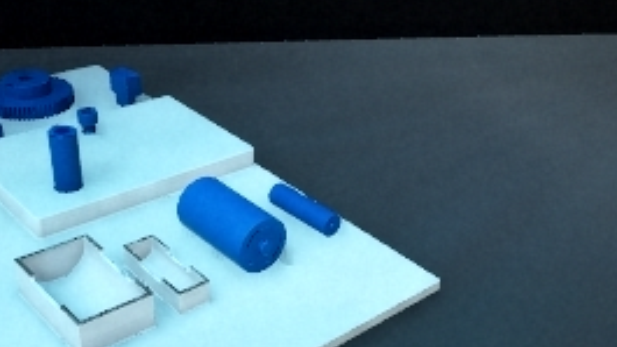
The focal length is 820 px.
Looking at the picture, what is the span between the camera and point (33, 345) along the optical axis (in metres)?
0.395

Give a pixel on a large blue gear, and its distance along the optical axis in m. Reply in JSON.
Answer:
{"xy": [43, 89], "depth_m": 0.616}

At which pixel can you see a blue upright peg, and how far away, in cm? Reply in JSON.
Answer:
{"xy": [73, 182], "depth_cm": 49.2}

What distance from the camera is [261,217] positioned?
44.0 cm

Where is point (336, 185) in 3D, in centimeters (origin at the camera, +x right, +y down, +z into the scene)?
(2.0, 0.8, 55.4)

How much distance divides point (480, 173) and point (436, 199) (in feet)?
0.176

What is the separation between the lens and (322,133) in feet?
2.043

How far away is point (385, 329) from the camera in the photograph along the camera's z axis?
1.387 ft

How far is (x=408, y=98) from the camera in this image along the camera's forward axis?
689 mm

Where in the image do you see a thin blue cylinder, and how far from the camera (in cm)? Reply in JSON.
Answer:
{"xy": [285, 199], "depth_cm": 50.0}

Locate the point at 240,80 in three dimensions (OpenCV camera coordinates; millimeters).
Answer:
(-55, -78, 706)

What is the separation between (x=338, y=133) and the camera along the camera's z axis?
624 millimetres

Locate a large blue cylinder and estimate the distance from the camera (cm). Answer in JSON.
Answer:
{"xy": [238, 217], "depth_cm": 44.3}

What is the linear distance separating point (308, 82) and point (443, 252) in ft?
0.875

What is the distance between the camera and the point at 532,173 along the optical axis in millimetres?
581

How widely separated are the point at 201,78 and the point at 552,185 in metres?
0.309

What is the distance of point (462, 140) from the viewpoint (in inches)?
24.53
